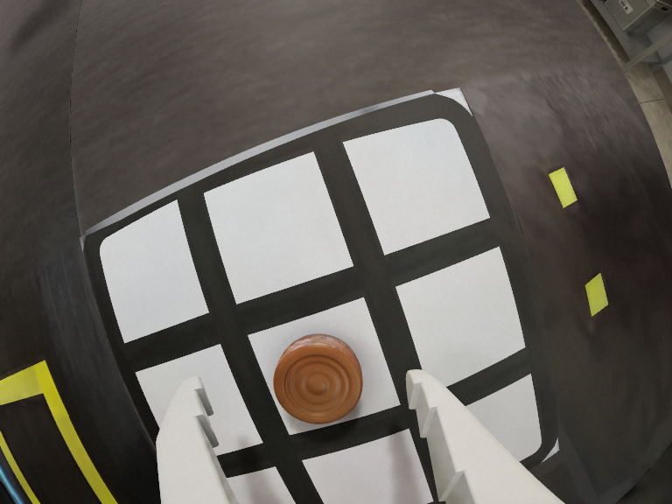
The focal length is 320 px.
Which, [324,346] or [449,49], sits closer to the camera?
[324,346]

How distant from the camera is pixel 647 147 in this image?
0.434 feet

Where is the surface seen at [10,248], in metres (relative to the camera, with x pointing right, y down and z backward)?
(-0.204, -0.002, -0.124)

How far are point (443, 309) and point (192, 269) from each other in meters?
0.107

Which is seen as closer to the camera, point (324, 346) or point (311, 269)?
point (324, 346)

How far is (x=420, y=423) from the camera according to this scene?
0.076 metres

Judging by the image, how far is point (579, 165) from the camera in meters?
0.130

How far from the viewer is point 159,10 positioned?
133 millimetres

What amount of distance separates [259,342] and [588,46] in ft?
0.881

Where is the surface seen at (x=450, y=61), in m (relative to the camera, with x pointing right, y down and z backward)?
(0.057, -0.095, -0.132)

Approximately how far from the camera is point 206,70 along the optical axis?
0.427 ft

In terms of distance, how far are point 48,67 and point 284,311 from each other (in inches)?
9.34

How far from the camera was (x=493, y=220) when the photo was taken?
0.128 metres

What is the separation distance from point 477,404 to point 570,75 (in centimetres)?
19.1

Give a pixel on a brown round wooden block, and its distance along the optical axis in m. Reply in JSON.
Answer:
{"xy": [311, 368], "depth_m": 0.106}

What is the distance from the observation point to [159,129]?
12.9cm

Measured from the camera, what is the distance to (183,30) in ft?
0.432
